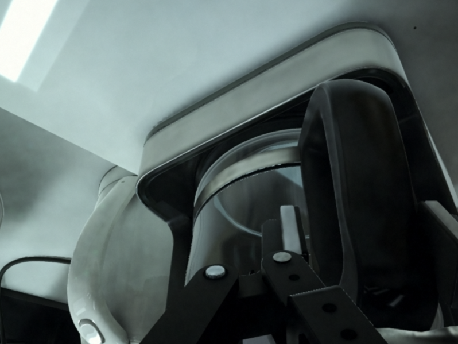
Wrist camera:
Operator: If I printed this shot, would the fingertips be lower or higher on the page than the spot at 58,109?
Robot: Lower.
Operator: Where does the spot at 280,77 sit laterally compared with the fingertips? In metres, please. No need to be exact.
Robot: Left by 0.03 metres.
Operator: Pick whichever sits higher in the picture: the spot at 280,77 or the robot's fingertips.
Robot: The spot at 280,77.
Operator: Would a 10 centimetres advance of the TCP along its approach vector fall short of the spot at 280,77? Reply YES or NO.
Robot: YES.
